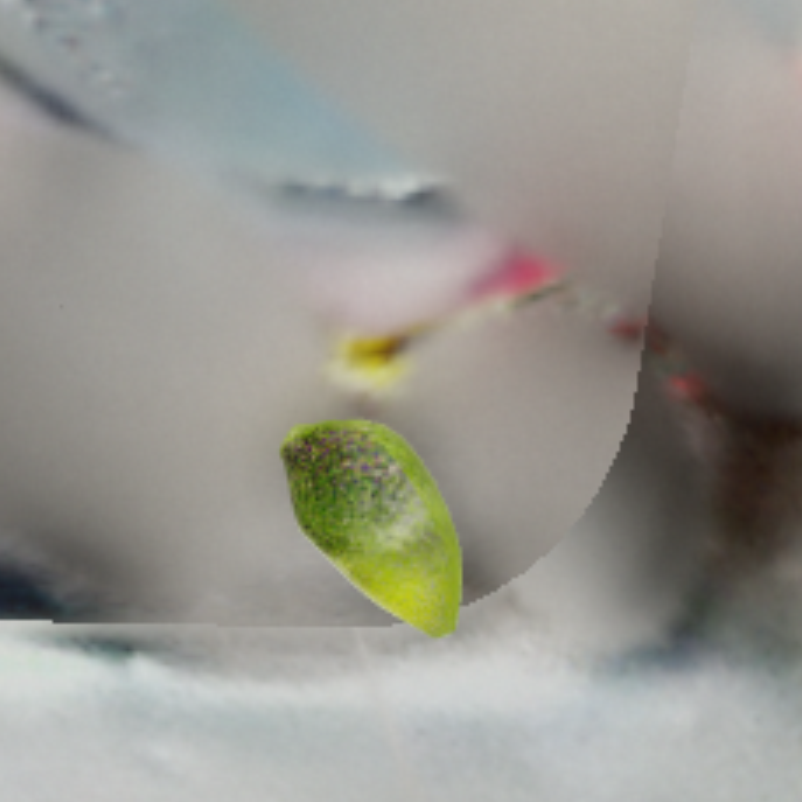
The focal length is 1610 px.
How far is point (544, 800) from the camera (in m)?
0.280
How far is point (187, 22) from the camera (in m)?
0.243
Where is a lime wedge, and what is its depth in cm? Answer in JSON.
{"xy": [408, 516], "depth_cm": 25.0}
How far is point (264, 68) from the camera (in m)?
0.245
